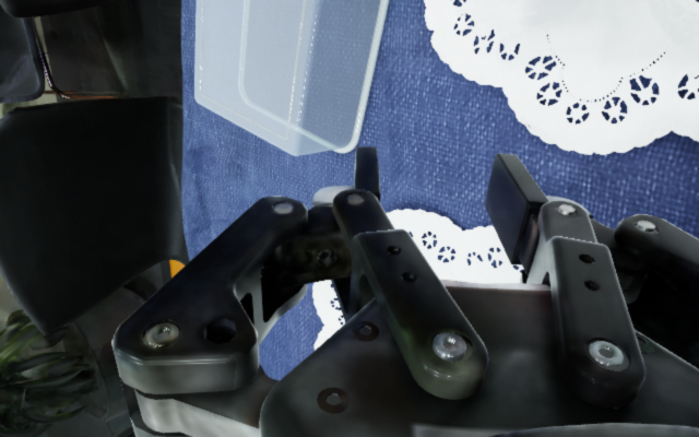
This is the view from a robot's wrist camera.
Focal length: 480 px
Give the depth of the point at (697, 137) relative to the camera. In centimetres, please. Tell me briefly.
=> Around 22.1 cm.
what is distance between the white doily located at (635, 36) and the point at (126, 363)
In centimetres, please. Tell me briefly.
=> 25.4 cm
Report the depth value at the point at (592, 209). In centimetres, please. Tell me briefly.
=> Around 27.0 cm.
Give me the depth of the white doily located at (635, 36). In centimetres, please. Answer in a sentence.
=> The white doily located at (635, 36) sits about 22.9 cm away.
